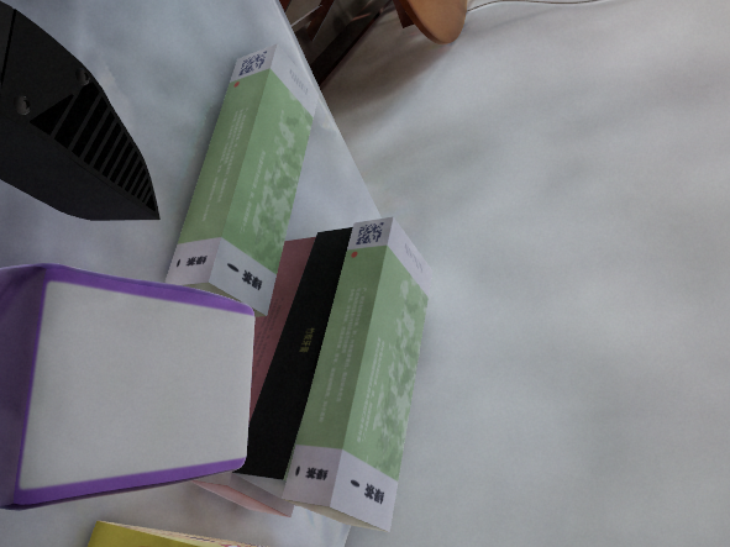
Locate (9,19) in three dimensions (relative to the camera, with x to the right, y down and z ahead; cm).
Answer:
(-6.9, -5.0, 10.4)

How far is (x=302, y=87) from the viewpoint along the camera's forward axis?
401 mm

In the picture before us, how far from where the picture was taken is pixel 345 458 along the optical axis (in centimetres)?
29.0

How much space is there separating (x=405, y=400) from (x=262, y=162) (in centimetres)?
18.4

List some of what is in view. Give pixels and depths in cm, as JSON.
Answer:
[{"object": "purple tissue box", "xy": [172, 372], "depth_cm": 18.2}, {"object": "green box", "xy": [330, 483], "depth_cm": 28.1}]

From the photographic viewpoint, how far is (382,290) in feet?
1.123

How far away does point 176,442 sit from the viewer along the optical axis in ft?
0.592

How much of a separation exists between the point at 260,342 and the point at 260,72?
0.616 ft

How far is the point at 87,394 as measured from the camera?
0.155 meters

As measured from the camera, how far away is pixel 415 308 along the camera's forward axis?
0.383 m

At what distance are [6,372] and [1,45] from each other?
8.7 cm

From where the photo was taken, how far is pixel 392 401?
341 mm

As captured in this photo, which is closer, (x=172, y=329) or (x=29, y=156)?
(x=29, y=156)

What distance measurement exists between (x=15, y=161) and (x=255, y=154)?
0.231m

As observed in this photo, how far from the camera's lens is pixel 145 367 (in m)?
0.173

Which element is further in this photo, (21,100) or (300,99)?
(300,99)

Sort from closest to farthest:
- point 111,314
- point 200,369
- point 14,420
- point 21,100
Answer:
point 21,100 → point 14,420 → point 111,314 → point 200,369

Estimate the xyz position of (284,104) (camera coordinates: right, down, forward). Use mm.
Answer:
(-57, -120, 381)
